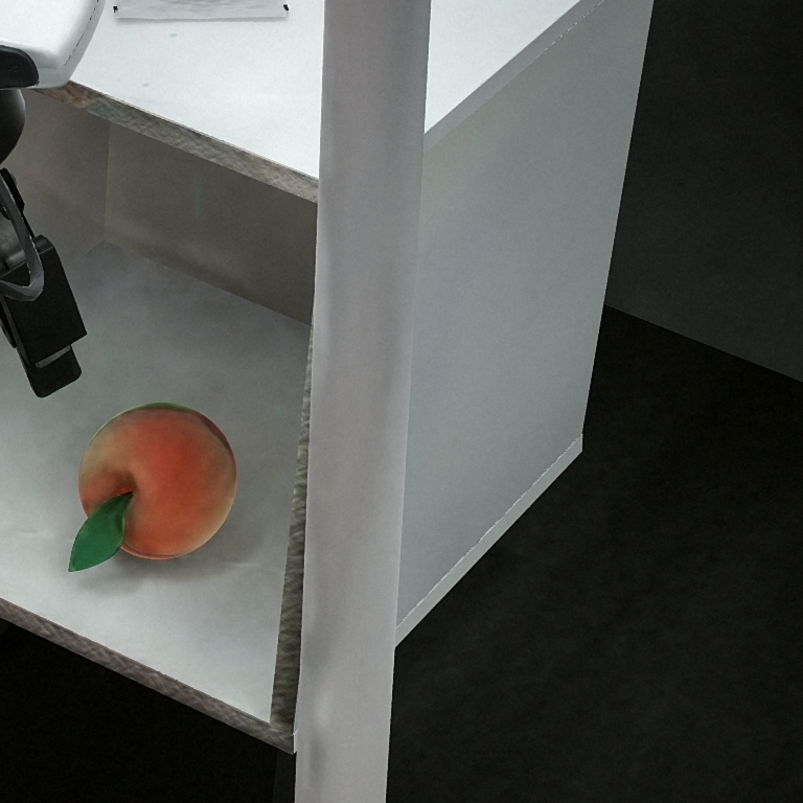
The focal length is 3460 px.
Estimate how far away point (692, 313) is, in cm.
277.9
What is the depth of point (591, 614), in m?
2.499
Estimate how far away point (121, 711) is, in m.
1.885
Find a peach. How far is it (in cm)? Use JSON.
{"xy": [181, 501], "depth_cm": 166.7}
